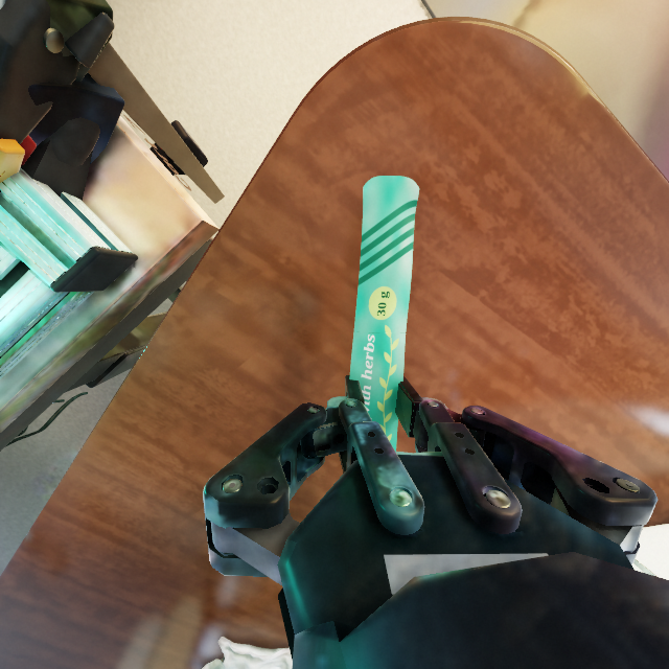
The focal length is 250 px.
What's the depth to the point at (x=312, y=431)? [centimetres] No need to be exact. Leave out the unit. 11
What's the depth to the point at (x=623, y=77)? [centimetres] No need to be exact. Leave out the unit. 84
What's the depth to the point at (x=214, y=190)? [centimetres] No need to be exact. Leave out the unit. 32
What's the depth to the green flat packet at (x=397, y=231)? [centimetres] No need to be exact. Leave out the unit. 14
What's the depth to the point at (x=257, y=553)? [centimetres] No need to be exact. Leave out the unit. 7
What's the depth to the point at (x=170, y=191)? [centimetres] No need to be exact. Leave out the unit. 18
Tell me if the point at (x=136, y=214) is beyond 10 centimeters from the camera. yes
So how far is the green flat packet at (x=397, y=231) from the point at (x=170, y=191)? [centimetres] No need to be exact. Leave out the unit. 16
